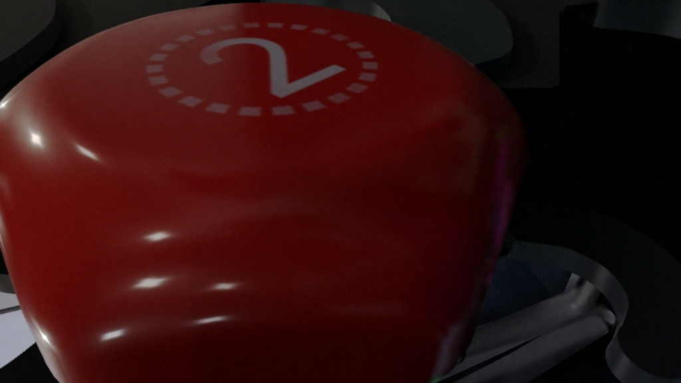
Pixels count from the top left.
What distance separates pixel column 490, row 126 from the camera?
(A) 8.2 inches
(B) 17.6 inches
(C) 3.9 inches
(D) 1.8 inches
D
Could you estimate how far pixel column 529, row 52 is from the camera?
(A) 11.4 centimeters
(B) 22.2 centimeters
A
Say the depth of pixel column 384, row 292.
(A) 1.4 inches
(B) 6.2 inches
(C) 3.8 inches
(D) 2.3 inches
A
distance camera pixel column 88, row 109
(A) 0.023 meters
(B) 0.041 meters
B
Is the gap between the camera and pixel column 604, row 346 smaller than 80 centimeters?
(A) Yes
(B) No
B
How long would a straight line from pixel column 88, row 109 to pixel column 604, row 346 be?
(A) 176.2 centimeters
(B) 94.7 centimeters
A
